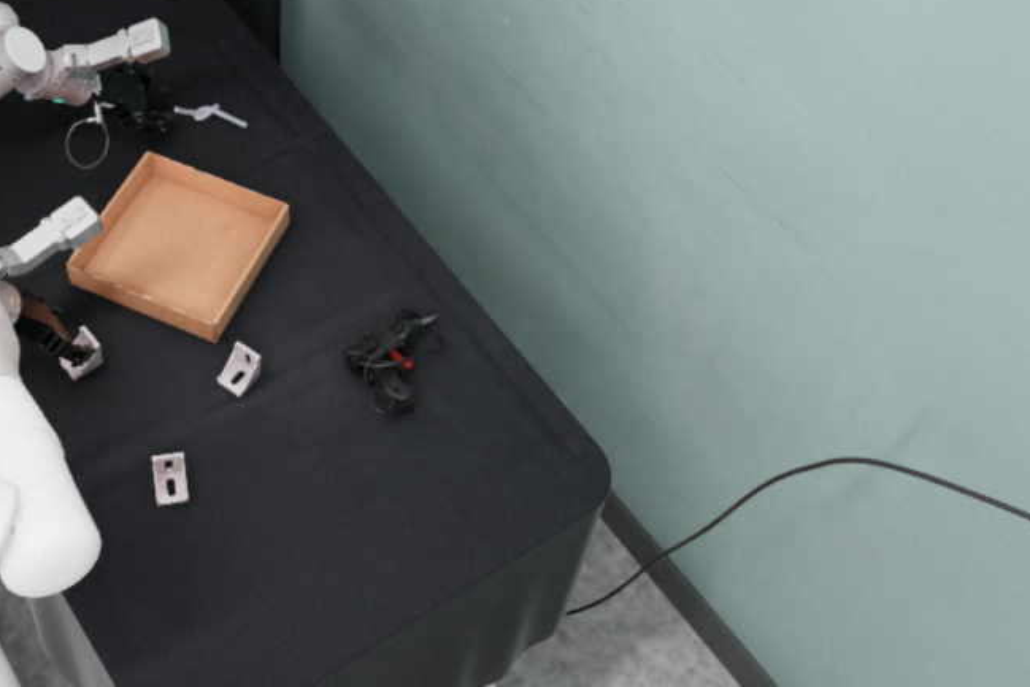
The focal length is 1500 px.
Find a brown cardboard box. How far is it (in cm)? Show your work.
Location: (170, 267)
Endpoints: (103, 212), (256, 275)
Span in the image = sqrt((256 - 103)**2 + (275 - 212)**2) = 165 px
Real span ~ 21.2 cm
Depth = focal length * real span / span in the image = 1500 * 21.2 / 165 = 192.7 cm
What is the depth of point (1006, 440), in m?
1.572
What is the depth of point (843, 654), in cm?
202.6
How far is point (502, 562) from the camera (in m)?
1.618
